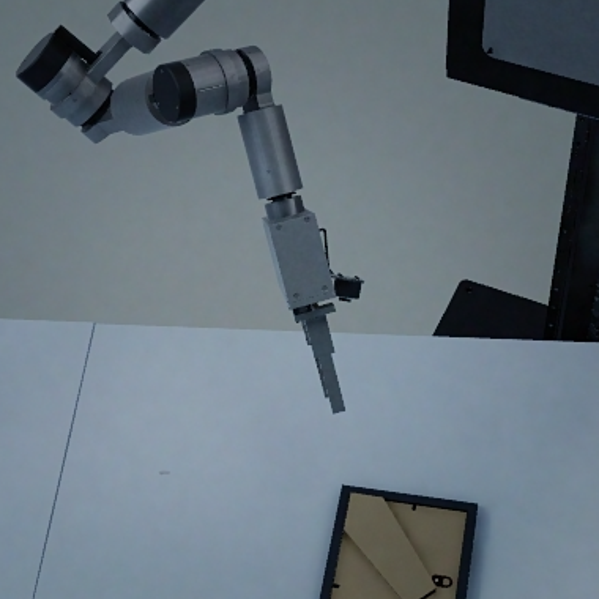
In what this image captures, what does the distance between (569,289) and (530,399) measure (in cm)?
39.6

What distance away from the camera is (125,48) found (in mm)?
1460

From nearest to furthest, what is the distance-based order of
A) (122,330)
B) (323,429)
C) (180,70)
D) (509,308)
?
(180,70) < (323,429) < (122,330) < (509,308)

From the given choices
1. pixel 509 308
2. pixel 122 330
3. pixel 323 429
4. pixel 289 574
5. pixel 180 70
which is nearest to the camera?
pixel 180 70

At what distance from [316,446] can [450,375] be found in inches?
7.20

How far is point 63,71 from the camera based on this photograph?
1457 millimetres

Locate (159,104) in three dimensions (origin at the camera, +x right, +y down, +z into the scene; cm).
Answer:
(-12.7, -17.7, 126.5)

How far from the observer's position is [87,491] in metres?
1.550

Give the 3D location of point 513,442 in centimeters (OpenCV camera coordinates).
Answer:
(24.0, 16.0, 156.5)

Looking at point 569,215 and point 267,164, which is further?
point 569,215

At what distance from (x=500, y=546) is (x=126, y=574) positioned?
0.400 metres

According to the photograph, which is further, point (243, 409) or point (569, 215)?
point (569, 215)

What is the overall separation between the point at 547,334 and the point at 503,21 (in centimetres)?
80.8

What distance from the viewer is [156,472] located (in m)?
1.562

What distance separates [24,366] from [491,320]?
83.0 cm

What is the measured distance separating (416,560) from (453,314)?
2.623 feet

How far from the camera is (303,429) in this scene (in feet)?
5.211

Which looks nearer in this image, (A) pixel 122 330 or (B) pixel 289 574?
(B) pixel 289 574

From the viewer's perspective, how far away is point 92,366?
165.9cm

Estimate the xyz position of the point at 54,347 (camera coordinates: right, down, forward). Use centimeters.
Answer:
(-29.7, 5.8, 168.0)

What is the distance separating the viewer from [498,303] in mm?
2221

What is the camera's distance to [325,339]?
127.4cm

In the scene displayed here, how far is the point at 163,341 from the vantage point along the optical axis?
66.05 inches
